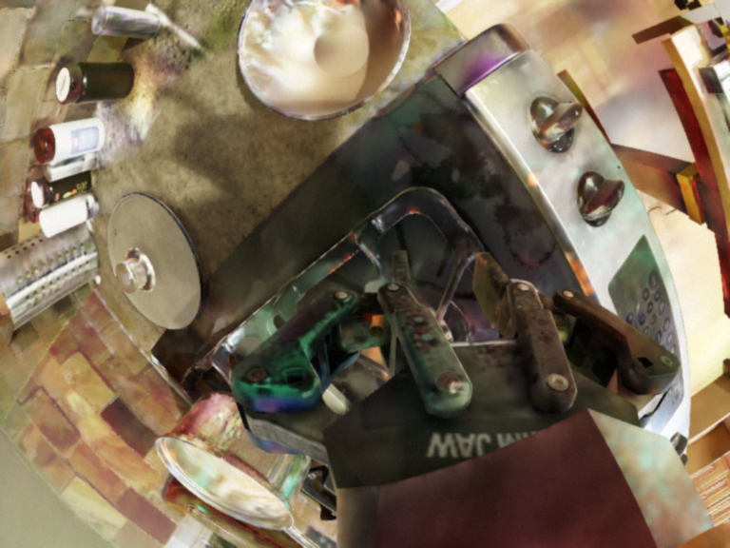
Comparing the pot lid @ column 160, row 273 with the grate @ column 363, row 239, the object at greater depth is the pot lid.
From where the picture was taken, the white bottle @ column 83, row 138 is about 28 cm away.
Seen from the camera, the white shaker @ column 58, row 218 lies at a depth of 30 cm.
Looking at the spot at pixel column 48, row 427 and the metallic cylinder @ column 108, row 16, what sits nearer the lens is the metallic cylinder @ column 108, row 16.
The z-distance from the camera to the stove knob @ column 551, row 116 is 21 cm.
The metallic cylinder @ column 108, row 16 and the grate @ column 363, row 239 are 33 cm apart.
